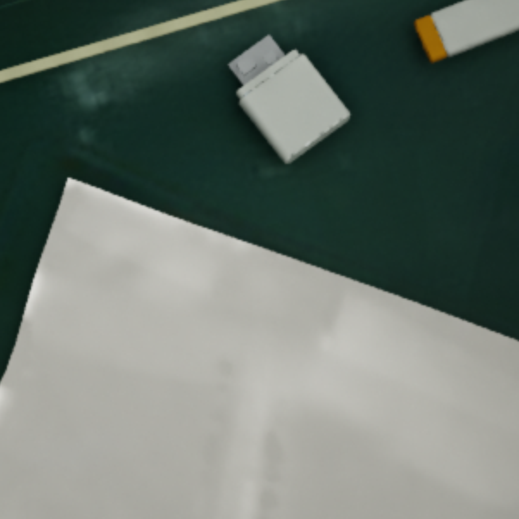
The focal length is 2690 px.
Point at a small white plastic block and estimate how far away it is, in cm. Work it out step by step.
Position in the image: (268, 100)
Endpoints: (248, 48), (319, 141)
Apparent size = sqrt((319 - 248)^2 + (141 - 48)^2) = 117 px
Physical size: about 6.1 cm
Distance = focal length * physical size / apparent size = 2690 * 6.1 / 117 = 140.2 cm
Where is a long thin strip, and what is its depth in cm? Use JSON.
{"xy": [73, 56], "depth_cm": 136.4}
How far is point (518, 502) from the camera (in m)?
1.302
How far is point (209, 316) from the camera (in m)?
1.330
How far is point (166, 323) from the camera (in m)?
1.330
